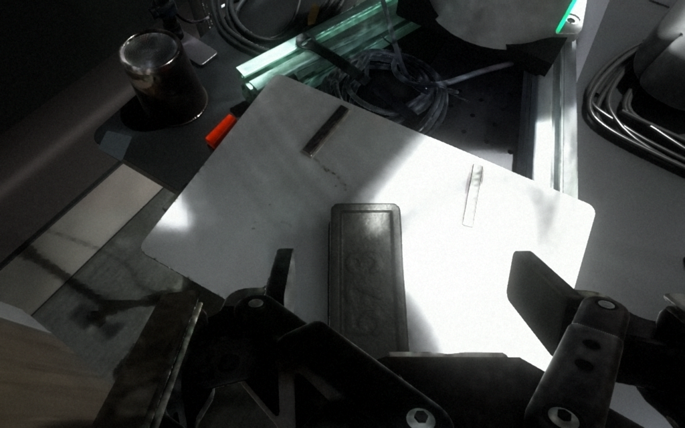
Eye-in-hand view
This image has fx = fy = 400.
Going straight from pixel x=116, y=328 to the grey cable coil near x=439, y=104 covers 118.9 cm.
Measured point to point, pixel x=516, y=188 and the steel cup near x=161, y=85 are 32.9 cm apart.
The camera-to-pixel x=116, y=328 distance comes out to 118.1 cm.
